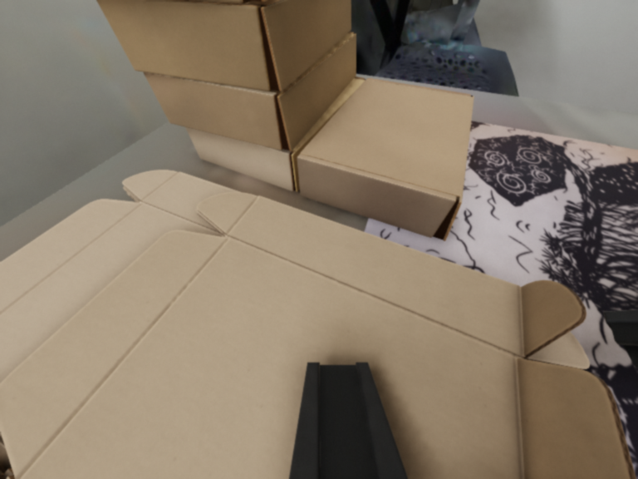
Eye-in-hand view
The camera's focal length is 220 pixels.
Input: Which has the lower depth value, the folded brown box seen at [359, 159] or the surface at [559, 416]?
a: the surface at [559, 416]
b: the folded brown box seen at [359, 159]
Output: a
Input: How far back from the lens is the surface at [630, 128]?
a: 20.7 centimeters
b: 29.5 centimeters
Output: b
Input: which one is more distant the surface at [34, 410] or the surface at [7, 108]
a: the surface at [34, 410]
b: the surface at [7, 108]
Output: b
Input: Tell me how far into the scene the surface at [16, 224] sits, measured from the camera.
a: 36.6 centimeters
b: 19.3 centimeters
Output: b
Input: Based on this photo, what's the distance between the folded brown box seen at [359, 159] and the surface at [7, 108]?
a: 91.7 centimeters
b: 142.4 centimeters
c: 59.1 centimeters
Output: c
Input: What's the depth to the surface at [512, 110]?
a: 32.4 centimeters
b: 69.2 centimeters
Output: a
